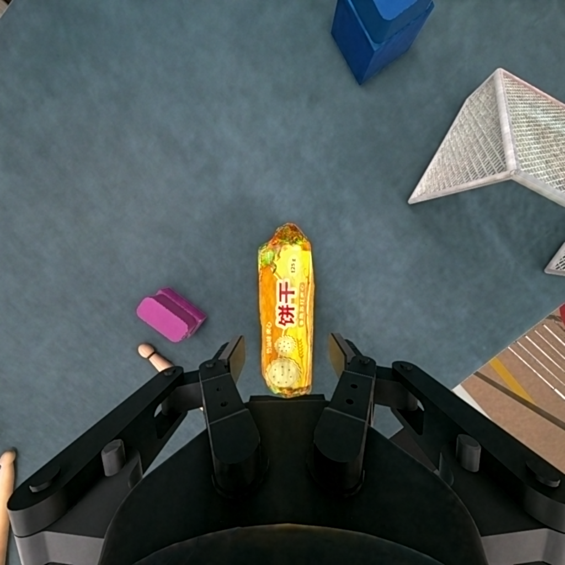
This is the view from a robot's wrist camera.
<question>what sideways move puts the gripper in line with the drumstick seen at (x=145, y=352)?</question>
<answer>left 0.182 meters</answer>
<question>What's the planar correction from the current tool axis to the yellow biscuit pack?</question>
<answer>left 0.003 meters and up 0.025 meters</answer>
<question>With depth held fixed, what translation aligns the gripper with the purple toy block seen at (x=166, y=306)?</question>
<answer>left 0.135 meters and up 0.012 meters</answer>
